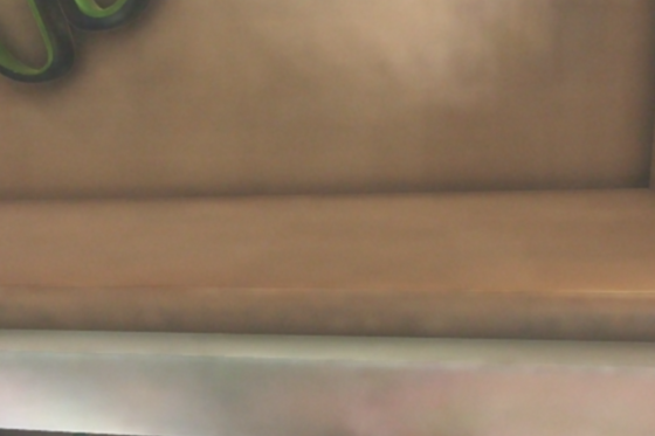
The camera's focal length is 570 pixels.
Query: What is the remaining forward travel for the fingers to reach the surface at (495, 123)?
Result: The surface at (495, 123): 7.0 cm.
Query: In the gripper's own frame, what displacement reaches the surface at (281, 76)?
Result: Move 3.5 cm to the left, 8.9 cm up and 7.9 cm forward.
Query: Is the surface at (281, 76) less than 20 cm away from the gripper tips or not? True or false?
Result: True.
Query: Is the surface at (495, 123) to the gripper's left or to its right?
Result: The answer is right.
